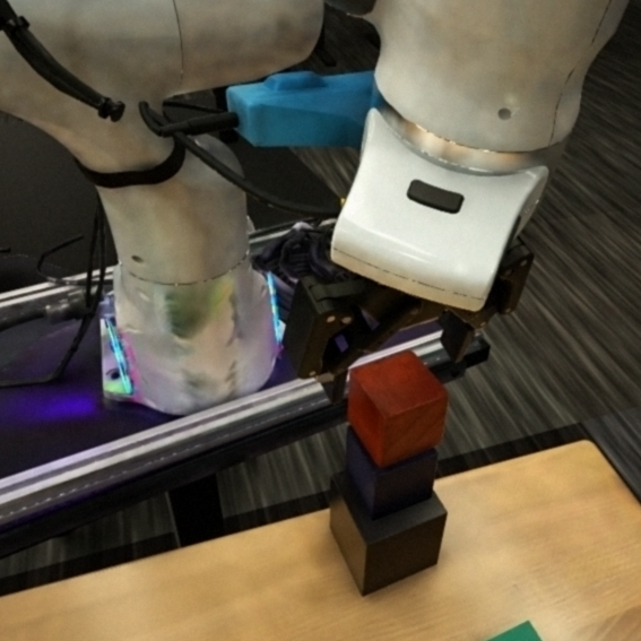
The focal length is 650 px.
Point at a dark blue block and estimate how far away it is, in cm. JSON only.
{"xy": [399, 484], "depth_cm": 45.0}
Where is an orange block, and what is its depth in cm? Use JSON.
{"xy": [390, 425], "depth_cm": 41.4}
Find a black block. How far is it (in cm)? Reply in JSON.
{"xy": [363, 552], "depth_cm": 45.5}
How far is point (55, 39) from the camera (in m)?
0.37
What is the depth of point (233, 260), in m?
0.54
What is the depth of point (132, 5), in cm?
38.9
